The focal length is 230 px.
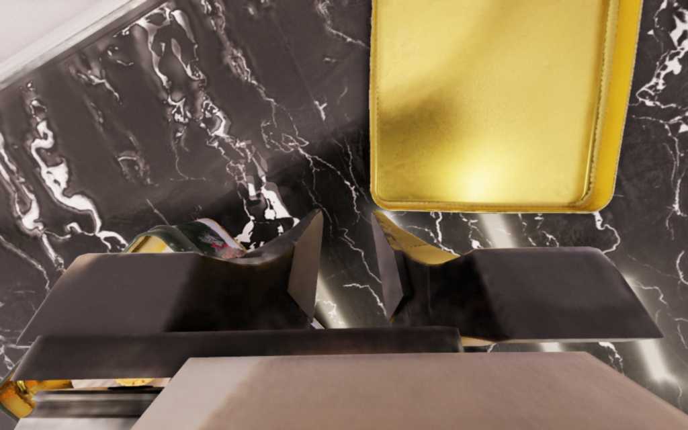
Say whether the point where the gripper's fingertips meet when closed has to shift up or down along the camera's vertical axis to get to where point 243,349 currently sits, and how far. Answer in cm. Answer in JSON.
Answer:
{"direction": "down", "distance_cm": 2.1}

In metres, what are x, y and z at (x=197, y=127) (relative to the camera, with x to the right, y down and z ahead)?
(-0.116, -0.069, 0.185)

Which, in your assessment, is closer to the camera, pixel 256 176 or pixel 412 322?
pixel 412 322

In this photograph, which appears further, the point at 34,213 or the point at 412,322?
the point at 34,213

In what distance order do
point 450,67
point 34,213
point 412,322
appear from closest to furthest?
point 412,322 → point 450,67 → point 34,213

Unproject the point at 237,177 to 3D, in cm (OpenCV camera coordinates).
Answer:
(-8.6, -3.0, 18.9)

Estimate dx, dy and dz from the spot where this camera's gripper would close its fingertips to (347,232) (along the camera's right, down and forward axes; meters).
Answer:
(0.001, 0.019, 0.046)

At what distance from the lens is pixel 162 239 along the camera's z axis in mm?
137

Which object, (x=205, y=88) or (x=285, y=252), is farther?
(x=205, y=88)

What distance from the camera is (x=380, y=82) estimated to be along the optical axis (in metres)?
0.176

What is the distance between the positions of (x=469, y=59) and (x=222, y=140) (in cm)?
19.9

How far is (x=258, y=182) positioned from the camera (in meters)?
0.189

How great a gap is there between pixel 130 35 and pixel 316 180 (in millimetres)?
179

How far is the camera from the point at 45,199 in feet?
0.641

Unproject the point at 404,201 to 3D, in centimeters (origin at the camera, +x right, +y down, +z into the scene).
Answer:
(4.8, -1.0, 18.5)

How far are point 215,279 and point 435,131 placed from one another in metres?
0.184

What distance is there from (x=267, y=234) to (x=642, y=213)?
300 millimetres

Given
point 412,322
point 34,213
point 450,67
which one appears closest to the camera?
point 412,322

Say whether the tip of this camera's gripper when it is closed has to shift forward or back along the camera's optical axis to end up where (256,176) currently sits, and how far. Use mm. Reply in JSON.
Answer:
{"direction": "forward", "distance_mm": 43}

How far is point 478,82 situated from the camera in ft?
0.573

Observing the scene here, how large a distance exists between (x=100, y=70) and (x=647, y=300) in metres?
0.477

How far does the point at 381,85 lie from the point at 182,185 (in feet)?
0.583

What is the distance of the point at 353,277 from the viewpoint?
19.6 centimetres

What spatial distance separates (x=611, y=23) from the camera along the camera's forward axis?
165 mm

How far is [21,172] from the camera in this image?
19.3cm

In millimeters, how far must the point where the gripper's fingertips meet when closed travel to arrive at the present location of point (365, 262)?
67

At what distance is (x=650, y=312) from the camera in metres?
0.192
